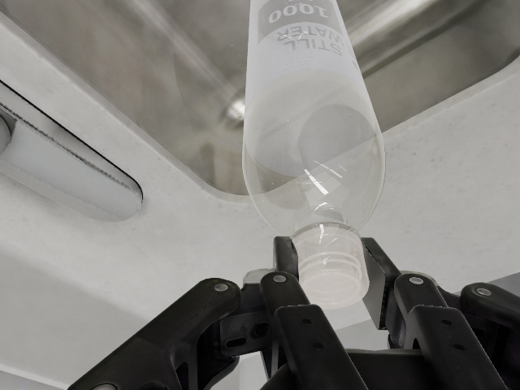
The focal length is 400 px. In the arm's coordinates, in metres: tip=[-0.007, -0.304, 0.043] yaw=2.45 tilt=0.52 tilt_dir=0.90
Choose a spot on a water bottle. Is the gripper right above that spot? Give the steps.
Water bottle: at (314, 68)
Spot straight below the gripper: (305, 144)
Offset right in the image ~ 0.000 m
Offset up in the image ~ 0.043 m
Image right, in the arm's axes = (cos(yaw), sin(yaw)) = (cos(2.45), sin(2.45)) = (-0.770, 0.638)
Image up, in the arm's axes = (-sin(yaw), cos(yaw)) = (-0.638, -0.770)
Move = offset right * image right + offset up * image up = 0.000 * (-0.770, 0.638) + 0.043 * (-0.638, -0.770) = (-0.027, -0.033) m
New position = tip + move = (-0.007, -0.304) + (-0.027, -0.033) = (-0.034, -0.337) m
Distance to move = sqrt((-0.027)**2 + (-0.033)**2) = 0.043 m
Lined up (within 0.02 m)? 0.043 >= 0.02, so no
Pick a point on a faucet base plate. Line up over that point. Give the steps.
Faucet base plate: at (41, 146)
Spot straight below the gripper: (305, 144)
Offset right in the image ~ -0.175 m
Offset up in the image ~ -0.036 m
Image right, in the arm's axes = (cos(yaw), sin(yaw)) = (cos(2.45), sin(2.45)) = (-0.770, 0.638)
Image up, in the arm's axes = (-sin(yaw), cos(yaw)) = (-0.638, -0.770)
Move = offset right * image right + offset up * image up = -0.175 * (-0.770, 0.638) + (-0.036) * (-0.638, -0.770) = (0.158, -0.084) m
New position = tip + move = (-0.007, -0.304) + (0.158, -0.084) = (0.151, -0.388) m
Distance to move = sqrt(0.158**2 + (-0.084)**2) = 0.179 m
Lined up already (within 0.02 m)? 0.179 >= 0.02, so no
